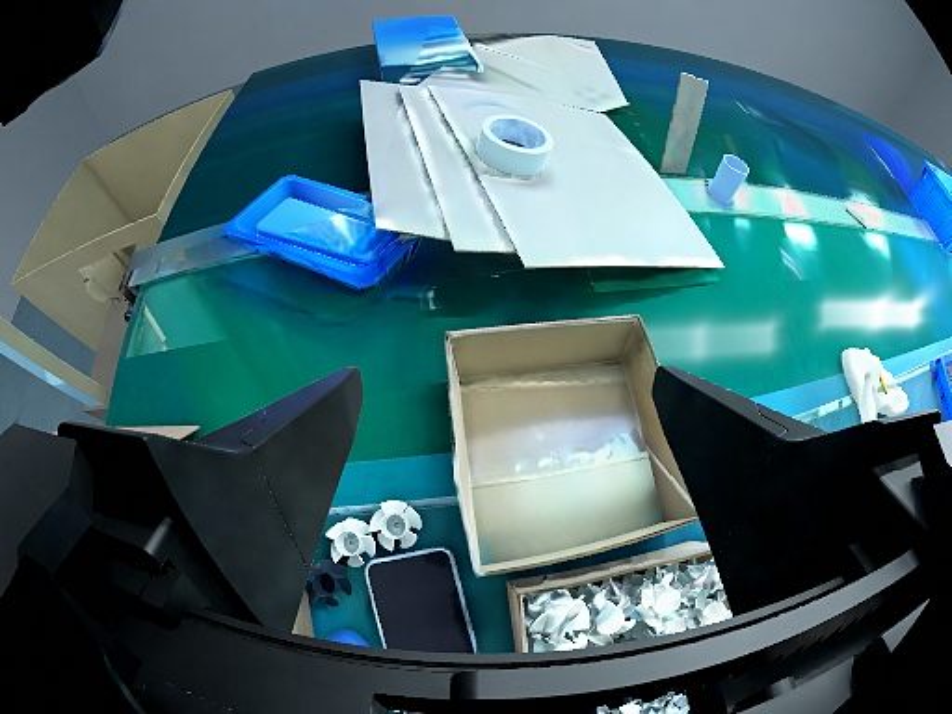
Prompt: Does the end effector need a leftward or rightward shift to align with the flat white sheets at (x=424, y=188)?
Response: Left!

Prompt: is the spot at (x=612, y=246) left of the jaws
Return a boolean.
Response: false

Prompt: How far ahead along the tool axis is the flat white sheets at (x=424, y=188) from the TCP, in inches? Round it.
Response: Close to 15 in.

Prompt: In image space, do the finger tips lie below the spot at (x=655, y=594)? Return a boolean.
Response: False.

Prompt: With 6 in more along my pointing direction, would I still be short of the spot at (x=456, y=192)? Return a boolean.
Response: true

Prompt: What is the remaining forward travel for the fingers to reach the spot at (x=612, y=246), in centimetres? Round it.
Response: About 33 cm, forward only.

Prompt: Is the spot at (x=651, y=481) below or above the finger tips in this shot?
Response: In the shot, the spot at (x=651, y=481) is below the finger tips.

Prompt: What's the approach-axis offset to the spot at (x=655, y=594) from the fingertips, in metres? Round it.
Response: Estimated 0.05 m.

